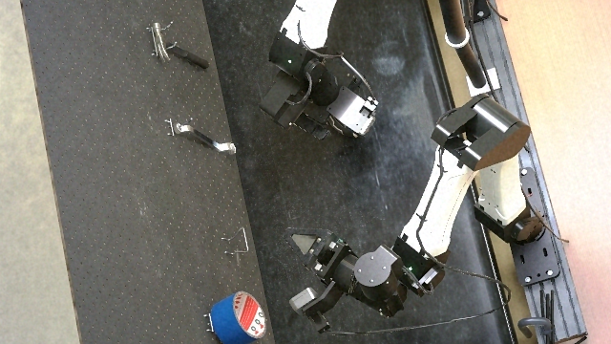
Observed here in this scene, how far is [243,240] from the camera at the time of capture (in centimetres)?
373.2

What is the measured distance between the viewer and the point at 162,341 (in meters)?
3.35

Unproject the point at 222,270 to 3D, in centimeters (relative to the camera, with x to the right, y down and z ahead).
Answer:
(-13.9, 16.6, 361.8)

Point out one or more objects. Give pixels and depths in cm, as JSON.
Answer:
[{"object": "silver wrench", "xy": [232, 151], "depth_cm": 377.9}, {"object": "hammer", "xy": [163, 43], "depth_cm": 369.4}, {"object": "blue tape roll", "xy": [229, 319], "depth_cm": 347.9}]

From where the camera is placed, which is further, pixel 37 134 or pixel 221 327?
pixel 37 134

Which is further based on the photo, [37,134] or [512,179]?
[37,134]

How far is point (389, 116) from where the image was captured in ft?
12.34

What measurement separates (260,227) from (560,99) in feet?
1.86

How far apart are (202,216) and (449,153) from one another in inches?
21.90

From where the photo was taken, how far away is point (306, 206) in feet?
12.32

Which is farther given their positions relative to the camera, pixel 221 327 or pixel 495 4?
pixel 495 4

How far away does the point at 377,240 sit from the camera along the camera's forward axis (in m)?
3.69

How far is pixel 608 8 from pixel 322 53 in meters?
0.55

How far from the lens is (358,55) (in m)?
3.82

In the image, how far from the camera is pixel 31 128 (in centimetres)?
486.2

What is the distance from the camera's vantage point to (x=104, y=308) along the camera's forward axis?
3.23m

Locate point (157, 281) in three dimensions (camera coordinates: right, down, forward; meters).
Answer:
(-0.234, 0.172, 3.403)

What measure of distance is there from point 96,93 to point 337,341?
23.64 inches
